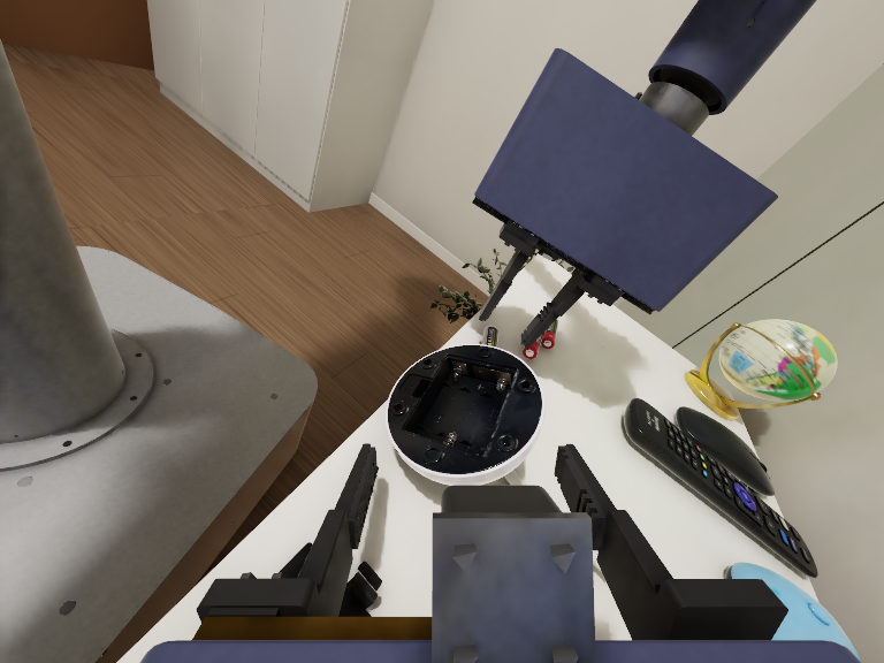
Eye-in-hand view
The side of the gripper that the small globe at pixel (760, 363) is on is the right.
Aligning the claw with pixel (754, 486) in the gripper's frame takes 12.0 in to the right and 6.1 in down.
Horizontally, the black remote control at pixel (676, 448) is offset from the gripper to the right.
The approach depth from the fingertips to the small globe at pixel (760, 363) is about 8.6 in.
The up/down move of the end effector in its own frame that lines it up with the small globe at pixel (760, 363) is 2.3 in down.
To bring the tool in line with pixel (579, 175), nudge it right.
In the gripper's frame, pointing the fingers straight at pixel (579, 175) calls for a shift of 2.7 in to the right and 5.0 in up.
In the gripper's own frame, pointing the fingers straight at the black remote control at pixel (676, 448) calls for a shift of 7.6 in to the right and 3.4 in down.
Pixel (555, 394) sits 6.9 in from the gripper's fingertips.
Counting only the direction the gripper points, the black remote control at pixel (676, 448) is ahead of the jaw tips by 4.3 in.
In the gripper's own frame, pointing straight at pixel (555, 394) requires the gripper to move down.
